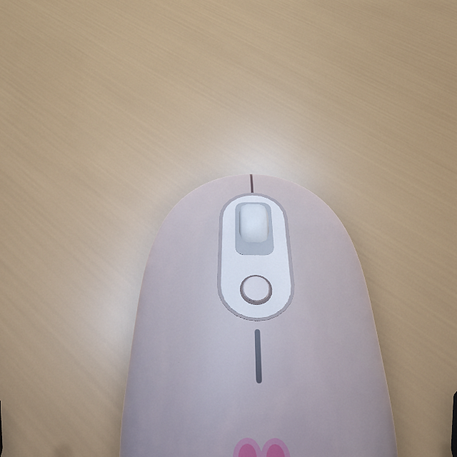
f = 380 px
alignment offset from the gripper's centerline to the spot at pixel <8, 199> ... Left 7.9 centimetres / up 4.6 centimetres
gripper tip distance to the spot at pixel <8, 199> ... 11.0 centimetres
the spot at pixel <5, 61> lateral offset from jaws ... Left 10.3 centimetres
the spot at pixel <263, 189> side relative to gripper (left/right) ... Right
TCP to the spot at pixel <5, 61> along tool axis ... 10.6 centimetres
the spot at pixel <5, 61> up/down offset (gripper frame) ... Up 11.0 centimetres
